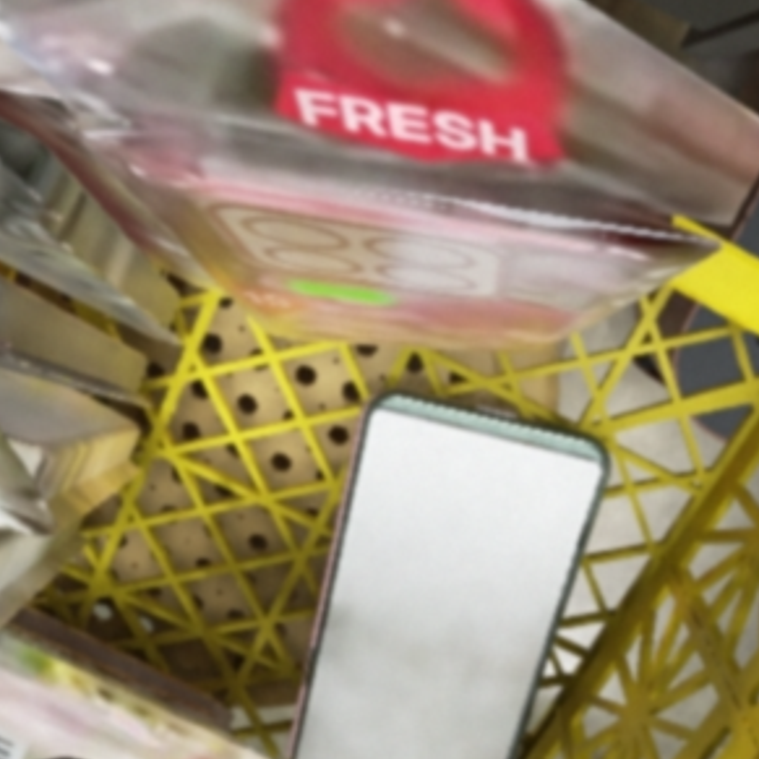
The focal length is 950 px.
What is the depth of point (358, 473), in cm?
30.6
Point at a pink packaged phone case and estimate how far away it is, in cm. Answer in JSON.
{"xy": [434, 207], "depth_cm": 13.4}
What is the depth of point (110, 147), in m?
0.136
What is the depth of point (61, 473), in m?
0.193
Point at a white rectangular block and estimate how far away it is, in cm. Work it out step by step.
Position in the image: (421, 622)
Opposite edges: (331, 604), (539, 656)
Size in pixels = sqrt((539 - 331)**2 + (656 - 604)**2) = 214 px
Real size ~ 7.4 cm
Distance = focal length * real size / size in pixels = 950 * 7.4 / 214 = 32.9 cm
